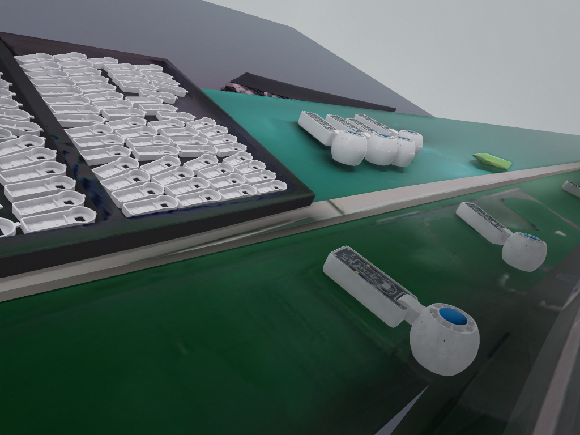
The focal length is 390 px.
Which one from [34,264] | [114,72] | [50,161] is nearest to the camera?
[34,264]

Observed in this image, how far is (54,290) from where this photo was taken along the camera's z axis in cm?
29.5

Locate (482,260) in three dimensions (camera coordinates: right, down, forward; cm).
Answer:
(31.4, 7.0, 63.5)

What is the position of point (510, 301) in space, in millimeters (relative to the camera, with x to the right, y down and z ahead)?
(317, 120, 562)

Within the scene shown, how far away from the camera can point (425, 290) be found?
49.7 cm

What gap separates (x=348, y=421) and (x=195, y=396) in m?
0.121

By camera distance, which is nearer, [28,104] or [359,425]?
[359,425]

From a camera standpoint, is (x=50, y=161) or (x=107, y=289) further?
(x=50, y=161)

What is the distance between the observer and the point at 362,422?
30.9 cm

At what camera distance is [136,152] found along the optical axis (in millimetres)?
441

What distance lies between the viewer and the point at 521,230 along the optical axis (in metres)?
0.827

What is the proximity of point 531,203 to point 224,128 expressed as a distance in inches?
34.09

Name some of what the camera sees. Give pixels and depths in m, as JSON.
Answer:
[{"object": "white handheld gadget", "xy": [440, 331], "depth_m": 0.356}, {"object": "cover", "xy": [118, 105], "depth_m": 0.525}]

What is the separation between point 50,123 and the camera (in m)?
0.411

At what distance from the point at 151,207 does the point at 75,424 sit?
0.659 ft

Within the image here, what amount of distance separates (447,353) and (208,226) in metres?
0.257

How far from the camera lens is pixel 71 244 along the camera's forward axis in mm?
297

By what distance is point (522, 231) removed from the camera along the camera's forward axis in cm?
82.3
